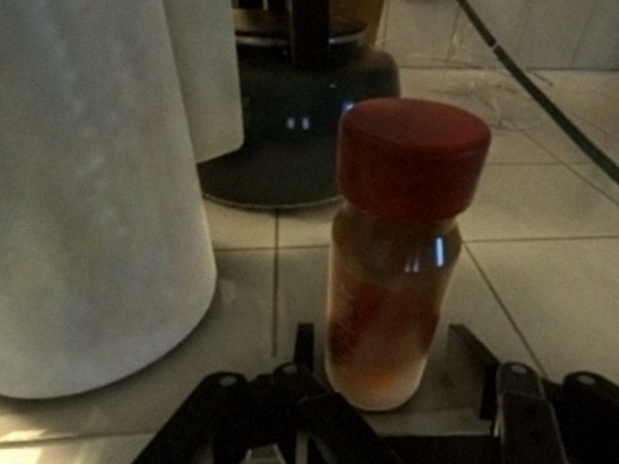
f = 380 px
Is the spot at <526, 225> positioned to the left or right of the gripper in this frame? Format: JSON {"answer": "right"}
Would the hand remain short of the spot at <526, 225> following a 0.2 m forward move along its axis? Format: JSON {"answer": false}
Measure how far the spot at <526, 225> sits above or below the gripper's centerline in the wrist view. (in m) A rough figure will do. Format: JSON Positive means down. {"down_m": -0.04}
